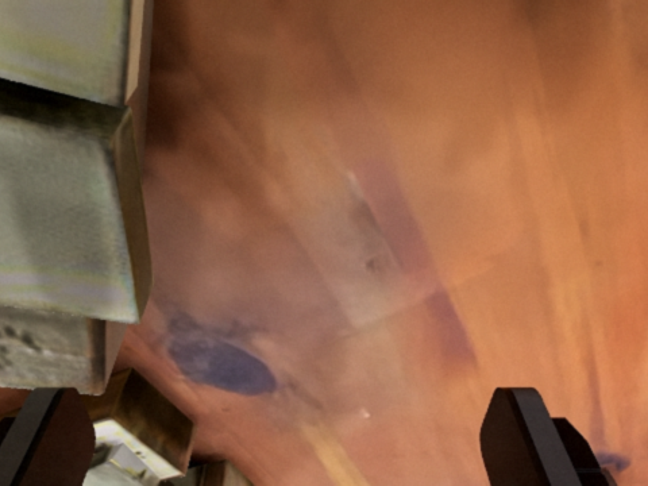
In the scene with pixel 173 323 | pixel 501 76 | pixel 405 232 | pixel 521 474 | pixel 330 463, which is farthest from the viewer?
pixel 330 463

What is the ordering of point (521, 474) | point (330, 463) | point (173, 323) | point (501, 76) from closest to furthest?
1. point (521, 474)
2. point (501, 76)
3. point (173, 323)
4. point (330, 463)

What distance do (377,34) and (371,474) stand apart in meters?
0.217

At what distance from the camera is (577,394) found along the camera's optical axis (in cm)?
22.1

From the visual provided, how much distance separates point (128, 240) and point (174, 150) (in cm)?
5.3

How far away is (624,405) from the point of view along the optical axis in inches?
8.94

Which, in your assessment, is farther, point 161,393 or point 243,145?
point 161,393

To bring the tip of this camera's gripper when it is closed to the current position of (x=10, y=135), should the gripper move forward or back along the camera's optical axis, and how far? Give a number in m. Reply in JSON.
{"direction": "back", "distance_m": 0.026}

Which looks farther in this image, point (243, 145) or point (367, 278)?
point (367, 278)

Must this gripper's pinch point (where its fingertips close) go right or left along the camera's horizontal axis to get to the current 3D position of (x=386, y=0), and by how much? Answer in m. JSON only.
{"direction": "right", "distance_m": 0.024}

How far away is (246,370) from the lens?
0.202 meters

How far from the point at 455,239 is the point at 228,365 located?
104mm

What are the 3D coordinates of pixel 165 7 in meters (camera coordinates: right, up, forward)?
(-0.039, 0.058, 0.120)

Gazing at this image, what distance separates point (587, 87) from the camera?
137mm

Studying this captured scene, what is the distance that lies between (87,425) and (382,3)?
0.393 ft

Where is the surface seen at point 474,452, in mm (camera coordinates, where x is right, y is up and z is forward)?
(75, -105, 246)

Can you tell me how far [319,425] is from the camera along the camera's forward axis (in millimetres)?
227

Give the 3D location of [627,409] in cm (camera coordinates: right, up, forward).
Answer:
(13.9, -7.7, 22.9)

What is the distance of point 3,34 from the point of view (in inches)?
2.92

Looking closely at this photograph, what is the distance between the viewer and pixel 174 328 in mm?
186

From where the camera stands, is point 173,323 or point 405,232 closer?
point 405,232

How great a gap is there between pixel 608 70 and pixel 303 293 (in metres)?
0.115

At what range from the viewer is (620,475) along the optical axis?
0.265m

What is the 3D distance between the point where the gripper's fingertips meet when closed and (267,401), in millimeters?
115

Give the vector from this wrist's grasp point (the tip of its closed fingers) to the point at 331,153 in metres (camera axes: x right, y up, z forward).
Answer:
(0.010, 0.059, 0.038)

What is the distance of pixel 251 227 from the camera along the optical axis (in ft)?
0.524

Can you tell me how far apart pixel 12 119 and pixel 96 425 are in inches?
5.39
